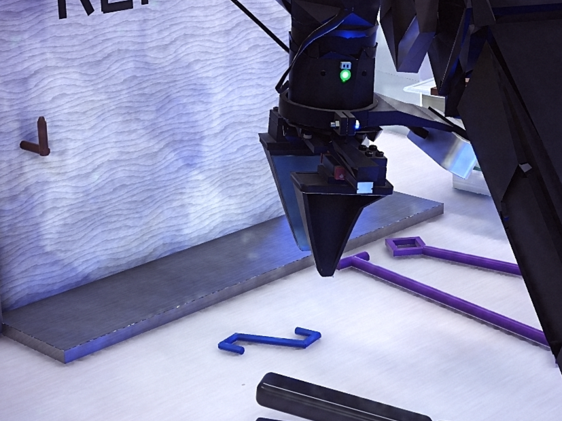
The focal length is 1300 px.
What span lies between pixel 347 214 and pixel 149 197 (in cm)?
21.6

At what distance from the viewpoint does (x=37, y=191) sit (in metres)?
0.916

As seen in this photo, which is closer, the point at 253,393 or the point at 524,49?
the point at 524,49

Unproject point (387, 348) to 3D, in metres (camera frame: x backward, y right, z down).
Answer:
(-0.871, 0.071, 0.093)

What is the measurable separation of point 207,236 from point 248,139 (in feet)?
0.283

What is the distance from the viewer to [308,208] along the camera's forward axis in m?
0.808

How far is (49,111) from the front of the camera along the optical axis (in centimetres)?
90.9

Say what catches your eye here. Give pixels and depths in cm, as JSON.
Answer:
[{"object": "purple rod", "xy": [458, 303], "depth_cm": 92.5}, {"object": "hook", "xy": [260, 339], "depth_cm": 87.9}]

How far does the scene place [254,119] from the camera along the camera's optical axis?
1.060 meters

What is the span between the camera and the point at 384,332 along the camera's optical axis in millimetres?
896

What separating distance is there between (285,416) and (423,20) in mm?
325

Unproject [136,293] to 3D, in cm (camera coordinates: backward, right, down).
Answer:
(-94.7, -10.5, 6.0)

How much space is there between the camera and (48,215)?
0.928 meters

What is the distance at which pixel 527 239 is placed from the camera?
49.7cm

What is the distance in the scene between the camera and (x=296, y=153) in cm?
87.5

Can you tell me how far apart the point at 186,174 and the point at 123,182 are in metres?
0.064

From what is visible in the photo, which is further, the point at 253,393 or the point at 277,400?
the point at 253,393

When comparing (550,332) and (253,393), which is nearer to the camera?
(550,332)
